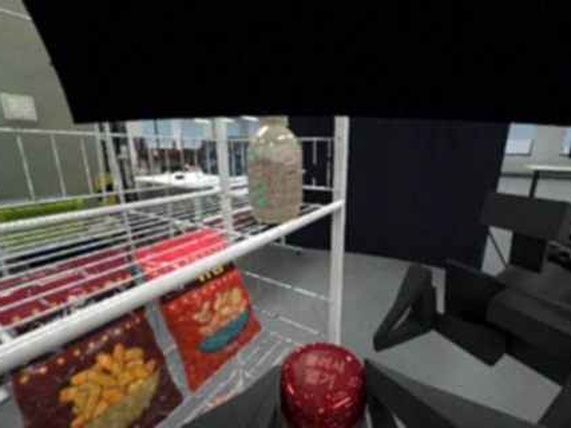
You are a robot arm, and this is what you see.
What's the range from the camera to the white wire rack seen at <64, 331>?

The camera is 4.5 inches from the white wire rack seen at <64, 331>.

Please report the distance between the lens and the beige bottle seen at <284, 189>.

10.6 inches.

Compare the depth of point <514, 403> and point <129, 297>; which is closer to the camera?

Point <129, 297> is nearer.

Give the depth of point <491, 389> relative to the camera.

Somewhere near 38.6 inches.

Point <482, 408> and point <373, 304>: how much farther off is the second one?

by 59.7 inches

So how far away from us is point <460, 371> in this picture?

Estimated at 42.2 inches.

